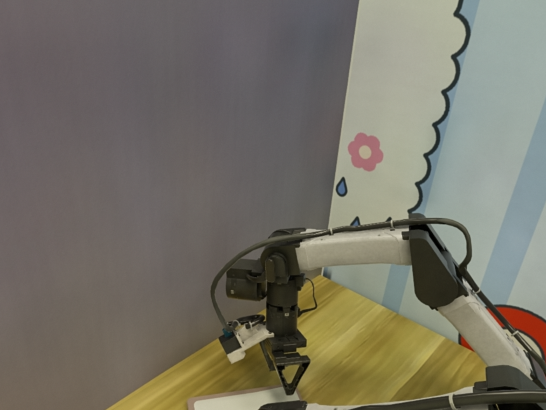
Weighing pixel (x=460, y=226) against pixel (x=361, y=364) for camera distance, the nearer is pixel (x=460, y=226).
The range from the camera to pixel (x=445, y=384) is 99.7 centimeters.
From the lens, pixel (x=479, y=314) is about 78.9 centimeters away.
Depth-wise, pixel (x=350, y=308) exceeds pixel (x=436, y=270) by 44.3 centimeters.
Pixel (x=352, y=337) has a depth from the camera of 109.7 centimeters.
